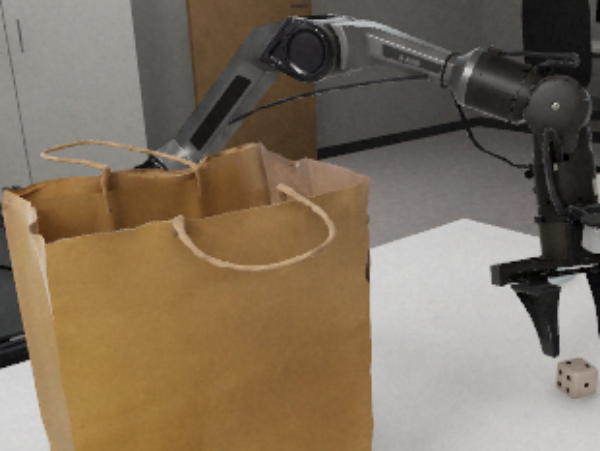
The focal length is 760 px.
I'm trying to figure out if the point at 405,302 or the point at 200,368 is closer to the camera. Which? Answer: The point at 200,368
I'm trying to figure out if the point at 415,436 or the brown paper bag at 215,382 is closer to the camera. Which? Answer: The brown paper bag at 215,382
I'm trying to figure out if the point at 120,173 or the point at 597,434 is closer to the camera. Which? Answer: The point at 120,173
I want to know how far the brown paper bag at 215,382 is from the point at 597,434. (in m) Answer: 0.381 metres
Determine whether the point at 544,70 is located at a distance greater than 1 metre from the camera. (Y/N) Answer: N
